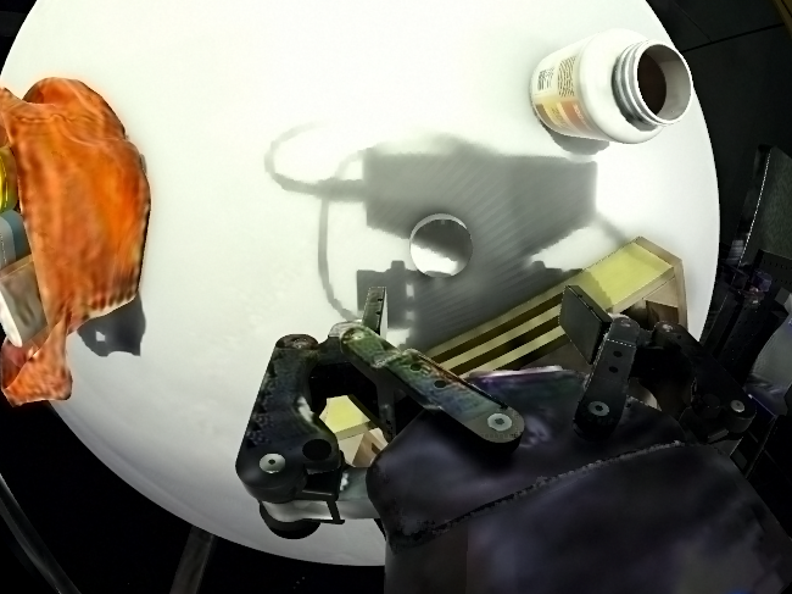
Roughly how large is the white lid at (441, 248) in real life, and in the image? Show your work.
Actual span ≈ 4.1 cm
Edge pixels: (441, 213), (441, 277)
Apparent span = 277 − 213 = 64 px
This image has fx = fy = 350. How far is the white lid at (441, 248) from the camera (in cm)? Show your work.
Depth = focal length × actual span / apparent span = 350 × 4.1 / 64 = 22.4 cm
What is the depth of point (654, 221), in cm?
22.5
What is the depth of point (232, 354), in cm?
25.2
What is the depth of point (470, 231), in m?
0.22
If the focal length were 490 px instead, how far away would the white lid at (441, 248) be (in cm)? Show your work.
Depth = focal length × actual span / apparent span = 490 × 4.1 / 64 = 31.4 cm
